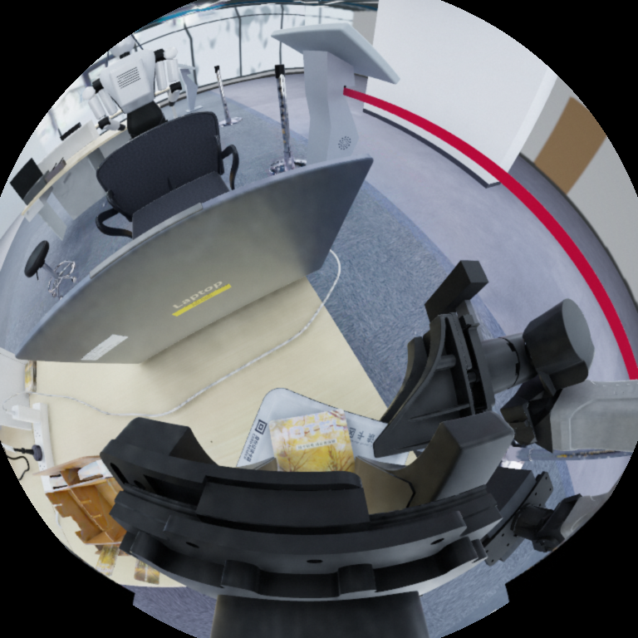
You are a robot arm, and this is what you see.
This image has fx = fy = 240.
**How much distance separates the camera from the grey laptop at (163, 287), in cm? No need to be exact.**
It's 17cm away.

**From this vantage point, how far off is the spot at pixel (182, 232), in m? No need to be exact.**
About 0.12m from the camera.

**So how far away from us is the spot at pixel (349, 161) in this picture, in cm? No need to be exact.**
Depth: 14cm.

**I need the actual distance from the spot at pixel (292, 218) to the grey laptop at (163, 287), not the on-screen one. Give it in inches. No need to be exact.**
Around 5in, point to point.

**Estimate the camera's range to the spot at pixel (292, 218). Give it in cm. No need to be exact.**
About 19cm from the camera.

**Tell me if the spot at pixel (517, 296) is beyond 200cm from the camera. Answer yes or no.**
No

